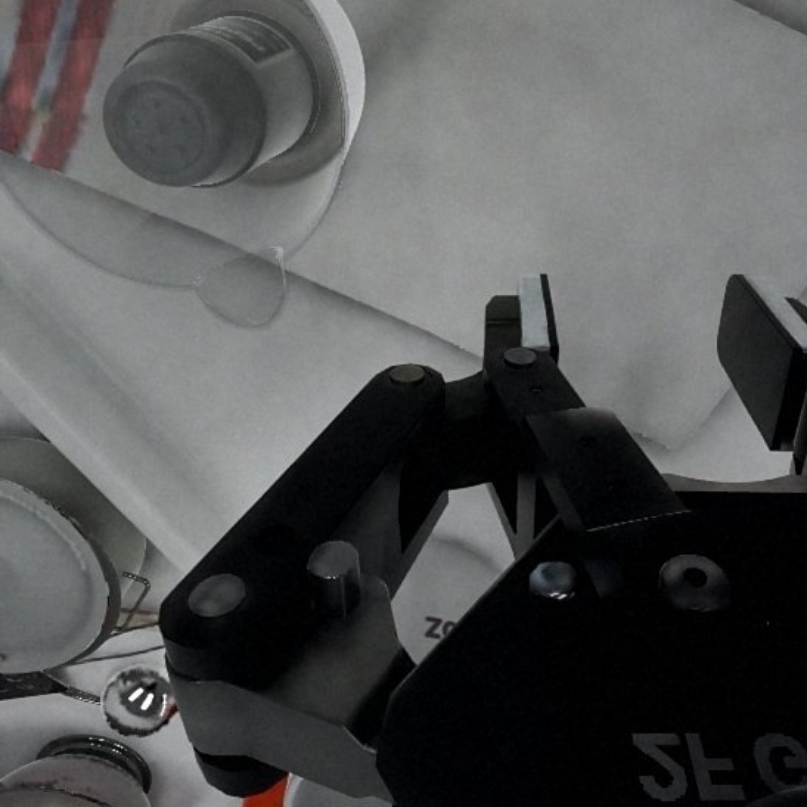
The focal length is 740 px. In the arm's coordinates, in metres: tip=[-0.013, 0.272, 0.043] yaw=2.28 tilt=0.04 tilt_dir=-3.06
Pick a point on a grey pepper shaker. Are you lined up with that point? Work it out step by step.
Grey pepper shaker: pixel (223, 68)
Going straight down, the gripper lands at: (580, 206)
Gap right in the image ~ -0.094 m
Gap up in the image ~ 0.050 m
Image right, in the arm's axes = (cos(yaw), sin(yaw)) = (cos(2.28), sin(2.28)) = (-0.651, 0.759)
Image up, in the arm's axes = (-sin(yaw), cos(yaw)) = (-0.759, -0.651)
Move = gap right * image right + gap up * image up = -0.094 * (-0.651, 0.759) + 0.050 * (-0.759, -0.651) = (0.023, -0.104) m
Target = tip + move = (-0.013, 0.272) + (0.023, -0.104) = (0.010, 0.168) m
Length of the move = sqrt(0.023**2 + (-0.104)**2) = 0.107 m
Lined up (within 0.02 m)? 0.107 >= 0.02, so no
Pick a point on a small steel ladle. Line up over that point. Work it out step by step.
Small steel ladle: pixel (136, 700)
Going straight down, the gripper lands at: (580, 206)
Gap right in the image ~ -0.195 m
Gap up in the image ~ -0.235 m
Image right, in the arm's axes = (cos(yaw), sin(yaw)) = (cos(2.28), sin(2.28)) = (-0.651, 0.759)
Image up, in the arm's axes = (-sin(yaw), cos(yaw)) = (-0.759, -0.651)
Move = gap right * image right + gap up * image up = -0.195 * (-0.651, 0.759) + (-0.235) * (-0.759, -0.651) = (0.305, 0.005) m
Target = tip + move = (-0.013, 0.272) + (0.305, 0.005) = (0.292, 0.277) m
Length of the move = sqrt(0.305**2 + 0.005**2) = 0.305 m
Already lined up (within 0.02 m)? 0.305 >= 0.02, so no
